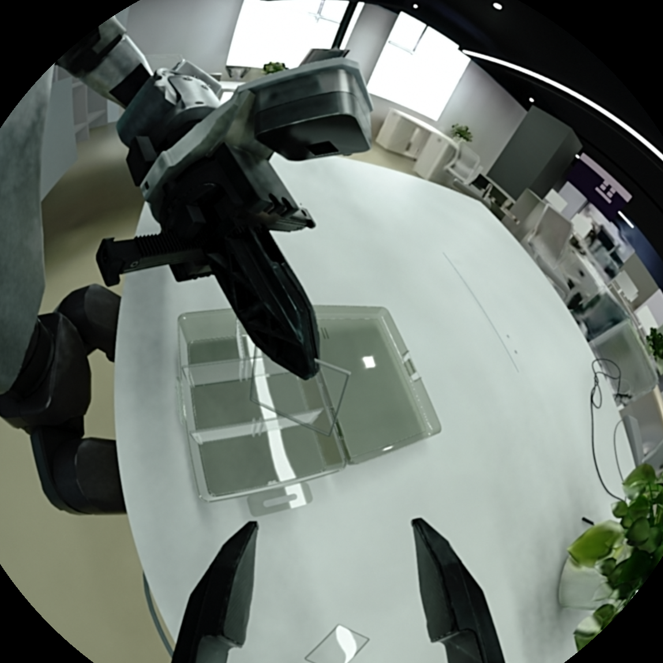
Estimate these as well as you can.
Report the depth value at the short clear divider seen at column 343, row 646. Tell me briefly. It's roughly 122 millimeters from the lens.
Estimate depth: the long clear divider seen at column 197, row 377. Tell me briefly. Maybe 218 millimeters.
Please verify whether the lens is less than 80 millimeters from the spot at pixel column 382, row 639. no
Can you tell if the spot at pixel column 283, row 324 is closer to the camera than the spot at pixel column 257, row 545? yes
